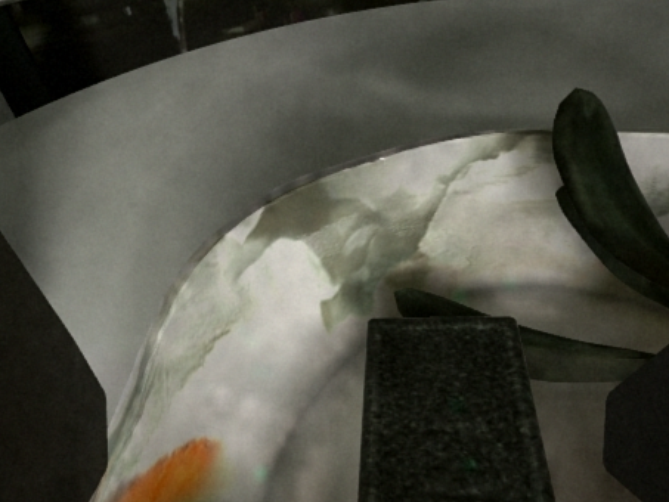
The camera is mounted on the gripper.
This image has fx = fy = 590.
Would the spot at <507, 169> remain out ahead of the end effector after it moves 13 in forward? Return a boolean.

False

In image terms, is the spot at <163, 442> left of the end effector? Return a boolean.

True

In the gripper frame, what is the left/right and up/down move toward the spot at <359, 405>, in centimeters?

Right: 2.1 cm, down: 4.8 cm

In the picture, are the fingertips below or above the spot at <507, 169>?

Below

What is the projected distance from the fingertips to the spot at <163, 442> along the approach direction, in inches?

3.3 in

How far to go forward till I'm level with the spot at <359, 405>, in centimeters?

12.8 cm

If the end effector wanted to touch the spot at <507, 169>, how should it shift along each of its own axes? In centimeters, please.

Right: 7.8 cm, up: 4.0 cm, forward: 14.2 cm

